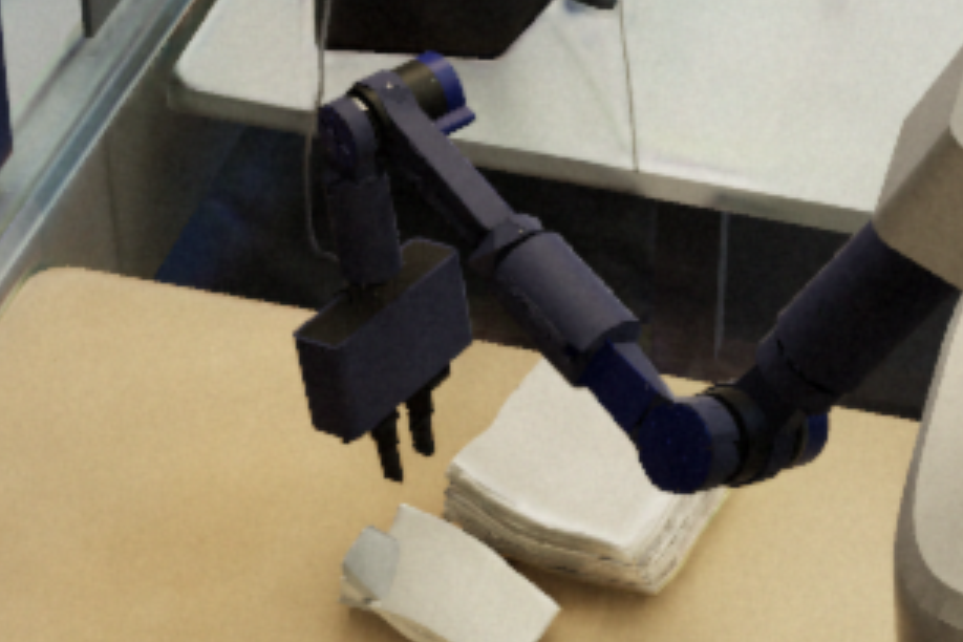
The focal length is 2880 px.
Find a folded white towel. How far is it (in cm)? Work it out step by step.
Position in the image: (454, 580)
Opposite edges: (354, 541), (540, 638)
Span in the image = √((540 - 354)² + (638 - 541)²) = 210 px
Real span ≈ 16.1 cm
Depth = focal length × real span / span in the image = 2880 × 16.1 / 210 = 220.8 cm
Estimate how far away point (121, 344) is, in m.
2.483
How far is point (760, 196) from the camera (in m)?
2.594
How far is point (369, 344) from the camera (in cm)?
209.8
